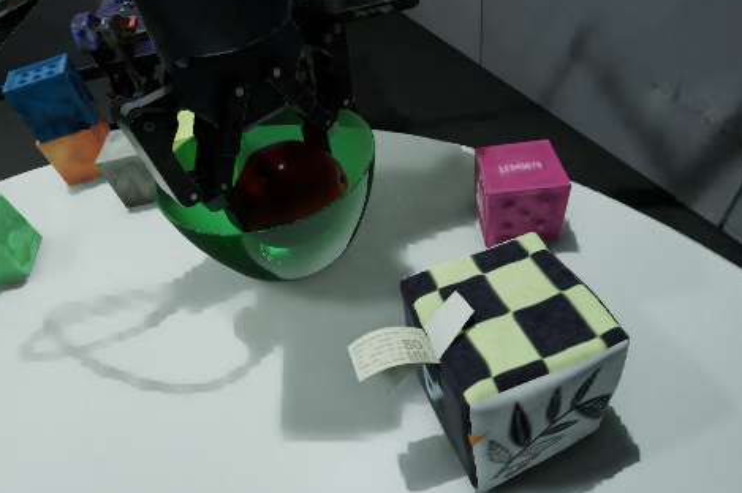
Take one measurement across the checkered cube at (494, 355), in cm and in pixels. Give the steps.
Actual size: about 11.2 cm
Edges: (414, 273), (577, 440)
Size in pixels = sqrt((577 - 414)^2 + (440 - 273)^2) = 233 px
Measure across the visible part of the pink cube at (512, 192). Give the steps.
Actual size: about 6.9 cm
Edges: (474, 196), (570, 188)
Size in pixels = sqrt((570 - 474)^2 + (196 - 188)^2) = 96 px
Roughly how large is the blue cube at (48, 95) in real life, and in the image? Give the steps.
Actual size: about 7.4 cm
Edges: (37, 63), (63, 137)
Size in pixels = sqrt((63 - 37)^2 + (137 - 63)^2) = 78 px
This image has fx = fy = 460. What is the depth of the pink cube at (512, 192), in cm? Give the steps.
Depth = focal length * actual size / size in pixels = 460 * 6.9 / 96 = 33.1 cm
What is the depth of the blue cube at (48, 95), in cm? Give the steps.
Depth = focal length * actual size / size in pixels = 460 * 7.4 / 78 = 43.6 cm
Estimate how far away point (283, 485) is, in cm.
24.5
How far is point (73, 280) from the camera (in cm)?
38.0
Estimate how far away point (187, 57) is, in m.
0.225
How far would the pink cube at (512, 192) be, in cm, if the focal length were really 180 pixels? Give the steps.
Depth = focal length * actual size / size in pixels = 180 * 6.9 / 96 = 12.9 cm
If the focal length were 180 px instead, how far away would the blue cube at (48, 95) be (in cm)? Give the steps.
Depth = focal length * actual size / size in pixels = 180 * 7.4 / 78 = 17.1 cm
